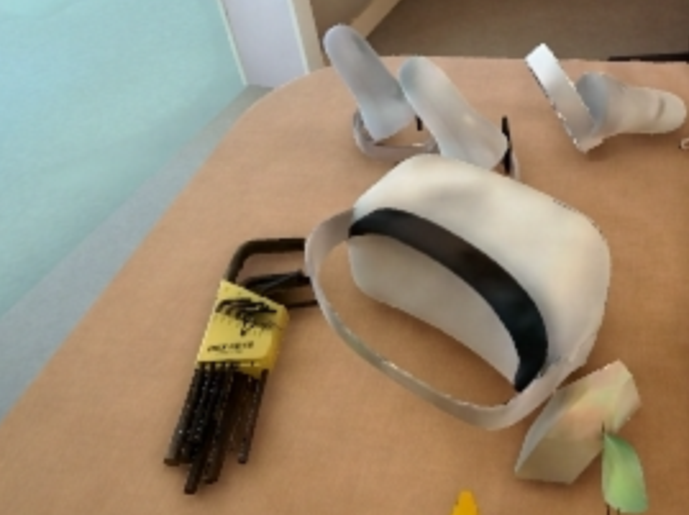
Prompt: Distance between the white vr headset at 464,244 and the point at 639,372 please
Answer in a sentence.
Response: Taking depth into account, the white vr headset at 464,244 and the point at 639,372 are 13.9 centimeters apart.

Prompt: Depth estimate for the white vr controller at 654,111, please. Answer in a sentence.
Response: The distance between the lens and the white vr controller at 654,111 is 54.2 centimeters.

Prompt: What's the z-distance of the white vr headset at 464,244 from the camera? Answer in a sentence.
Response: The z-distance from the camera to the white vr headset at 464,244 is 38.6 centimeters.

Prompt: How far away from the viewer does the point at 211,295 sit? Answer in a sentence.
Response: The point at 211,295 appears at a camera distance of 53.2 centimeters.

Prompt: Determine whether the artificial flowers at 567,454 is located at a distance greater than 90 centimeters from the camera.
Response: no

